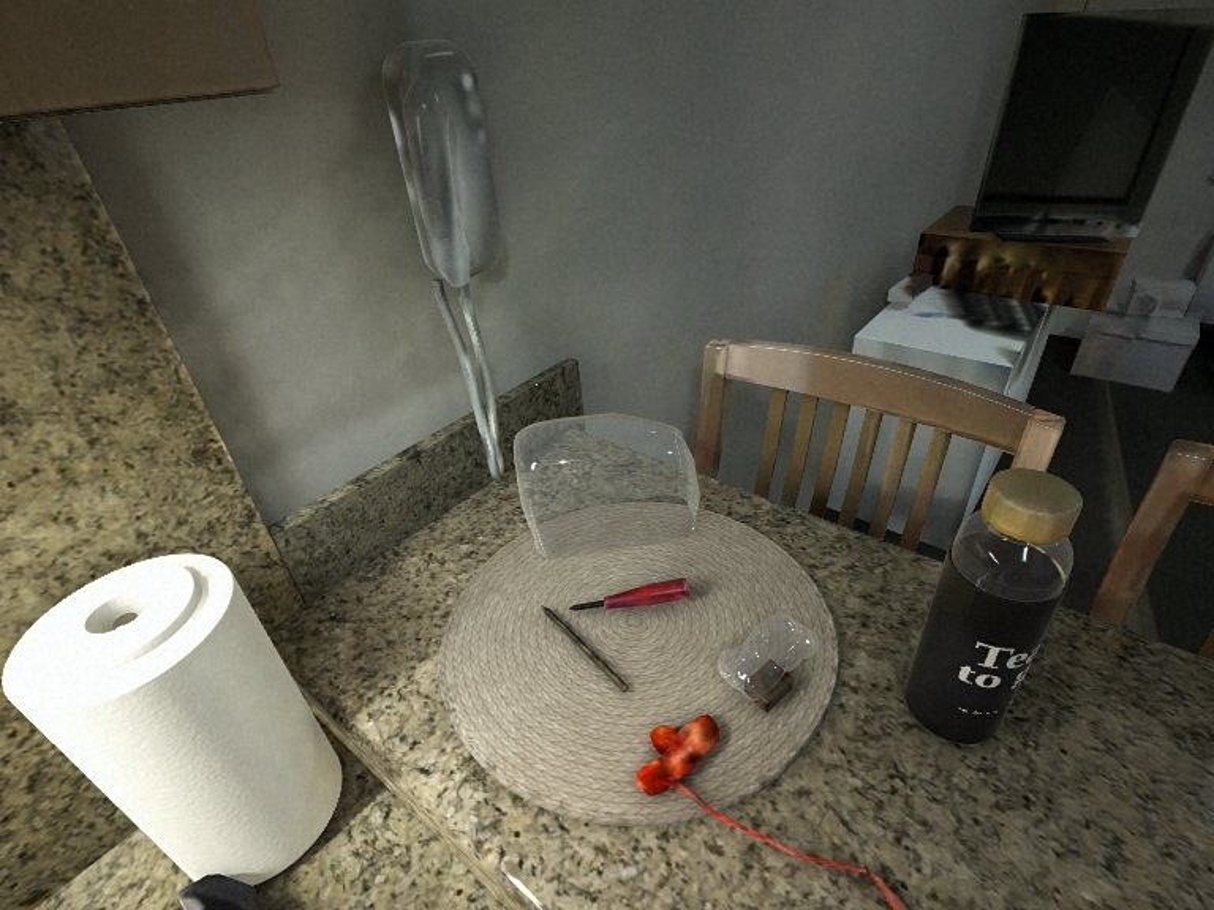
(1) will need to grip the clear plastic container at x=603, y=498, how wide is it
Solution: 18.8cm
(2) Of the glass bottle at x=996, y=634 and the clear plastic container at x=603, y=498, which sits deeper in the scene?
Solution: the clear plastic container
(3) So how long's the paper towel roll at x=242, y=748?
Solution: 29.7cm
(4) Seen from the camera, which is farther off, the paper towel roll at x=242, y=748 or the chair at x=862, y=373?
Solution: the chair
